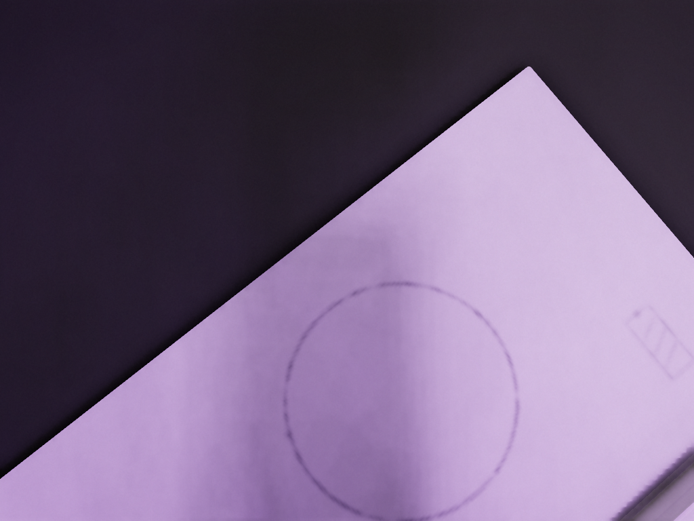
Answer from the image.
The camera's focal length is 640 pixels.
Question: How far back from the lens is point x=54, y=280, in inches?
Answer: 7.0 in.

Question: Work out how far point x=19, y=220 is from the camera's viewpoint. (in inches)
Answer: 7.0 in.

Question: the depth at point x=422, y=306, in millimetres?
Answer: 173 mm.

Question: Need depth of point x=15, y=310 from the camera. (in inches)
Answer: 6.9 in.

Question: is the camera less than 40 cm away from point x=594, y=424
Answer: Yes.

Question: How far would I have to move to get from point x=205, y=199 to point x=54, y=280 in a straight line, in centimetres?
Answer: 4.7 cm.

